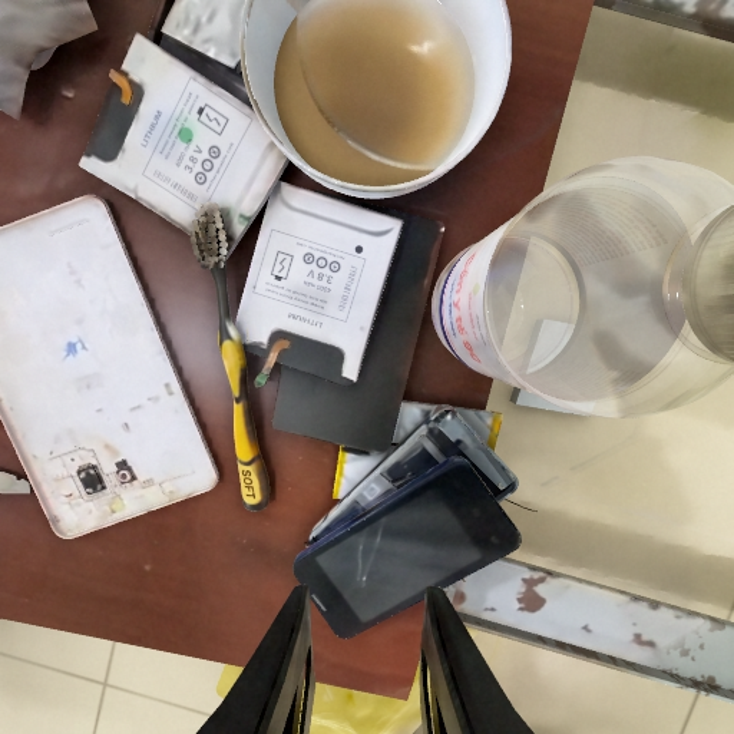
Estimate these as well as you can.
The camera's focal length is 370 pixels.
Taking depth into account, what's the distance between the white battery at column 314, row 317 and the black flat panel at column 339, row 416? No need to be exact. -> Around 6 cm
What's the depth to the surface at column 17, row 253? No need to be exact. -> Around 21 cm
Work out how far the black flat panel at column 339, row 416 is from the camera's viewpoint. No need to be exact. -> Around 22 cm
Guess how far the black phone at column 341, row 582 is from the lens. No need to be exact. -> Around 21 cm
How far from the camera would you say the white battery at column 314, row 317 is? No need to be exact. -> Around 21 cm
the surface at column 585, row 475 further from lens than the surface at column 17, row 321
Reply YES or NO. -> YES
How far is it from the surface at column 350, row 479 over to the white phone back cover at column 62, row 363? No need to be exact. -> Around 18 cm
